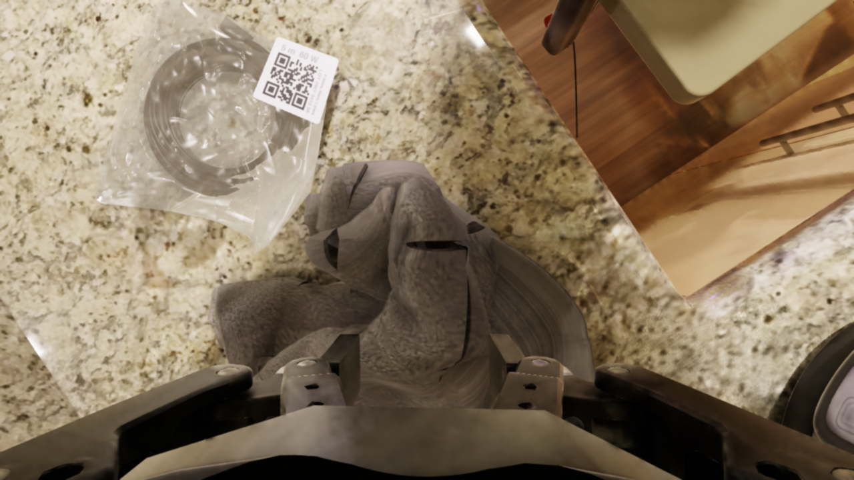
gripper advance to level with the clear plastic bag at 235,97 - 16.7 cm
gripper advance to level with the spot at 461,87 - 17.9 cm
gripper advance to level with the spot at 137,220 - 18.5 cm
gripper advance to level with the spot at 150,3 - 18.5 cm
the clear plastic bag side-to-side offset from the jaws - 15.1 cm left
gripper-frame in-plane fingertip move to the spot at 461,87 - 2.9 cm right and 16.8 cm up
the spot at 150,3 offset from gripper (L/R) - 23.0 cm left
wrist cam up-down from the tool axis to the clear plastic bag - 15.7 cm up
